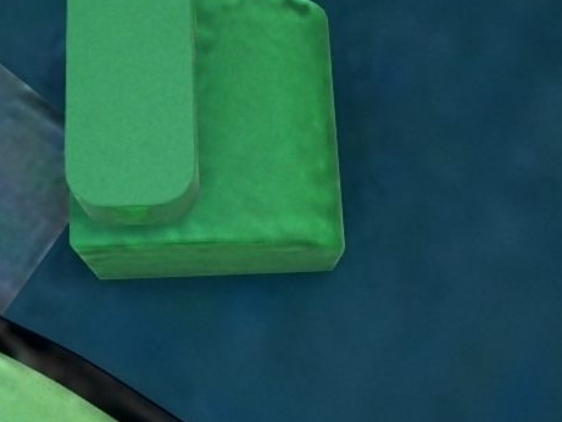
The distance from the camera to the surface at (273,412) comes out to 20 centimetres.
Of the pair the green toy block near (150,51) and the surface at (279,0), the one farther out is the surface at (279,0).
Along the camera's viewing axis, the surface at (42,421) is 19 centimetres out.
The surface at (517,131) is at a depth of 22 centimetres.
The Euclidean distance from the green toy block near (150,51) to the surface at (42,421) measures 9 centimetres.
